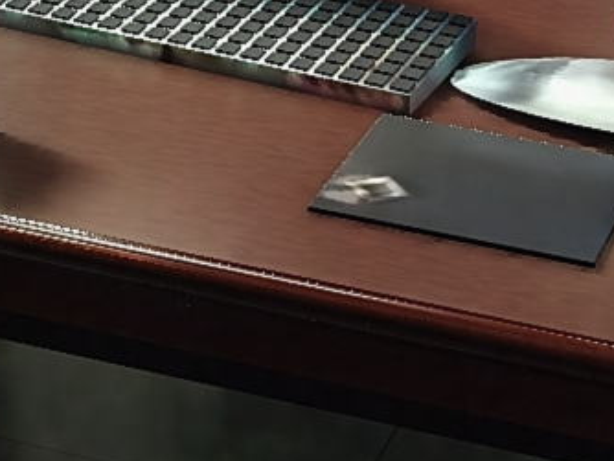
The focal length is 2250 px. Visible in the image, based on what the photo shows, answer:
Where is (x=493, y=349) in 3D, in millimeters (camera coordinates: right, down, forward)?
(112, 72, 1348)

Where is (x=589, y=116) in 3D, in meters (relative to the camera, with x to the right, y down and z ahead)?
(0.199, -0.080, 1.587)

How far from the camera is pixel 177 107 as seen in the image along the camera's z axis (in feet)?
5.28

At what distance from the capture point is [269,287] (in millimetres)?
1388

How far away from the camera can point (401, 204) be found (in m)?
1.48

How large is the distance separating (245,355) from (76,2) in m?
0.41

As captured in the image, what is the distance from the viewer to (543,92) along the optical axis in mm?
1635

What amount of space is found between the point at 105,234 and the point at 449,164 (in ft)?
0.82

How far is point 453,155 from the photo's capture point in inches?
60.93

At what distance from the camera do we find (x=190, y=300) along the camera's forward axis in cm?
141.3

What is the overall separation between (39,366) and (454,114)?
125.2cm

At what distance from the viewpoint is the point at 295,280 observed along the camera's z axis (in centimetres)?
139.3

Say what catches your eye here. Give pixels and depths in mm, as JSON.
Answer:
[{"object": "flat keyboard", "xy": [217, 8], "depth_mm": 1716}, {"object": "mouse mat", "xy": [421, 173], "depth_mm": 1520}]

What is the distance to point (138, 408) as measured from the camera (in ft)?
8.82
